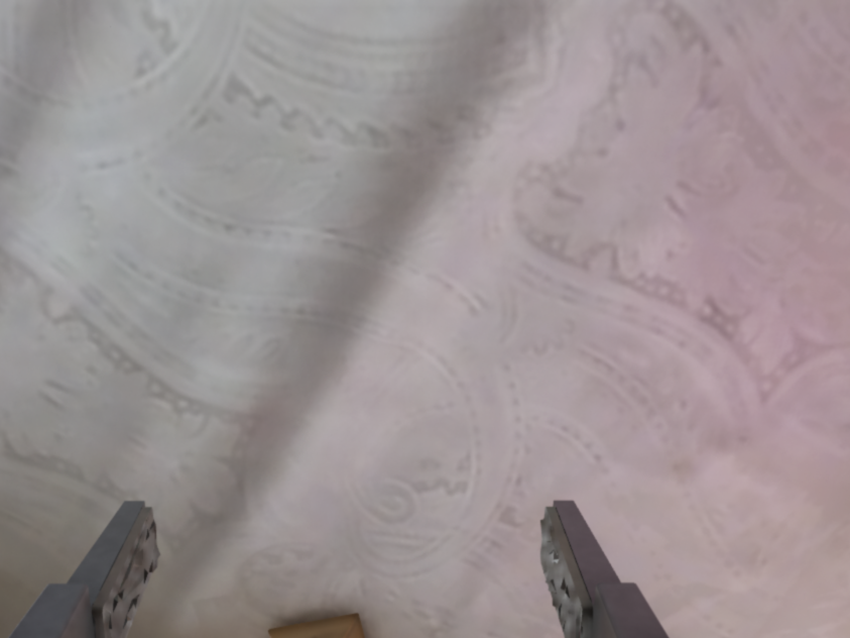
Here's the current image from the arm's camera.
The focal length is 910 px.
From the fingertips, the distance to point (616, 521) comes to 14 cm.
The arm's lateral step to align the jaws with point (315, 109) is 1 cm left.
The approach depth from the fingertips to point (461, 73) is about 8 cm.
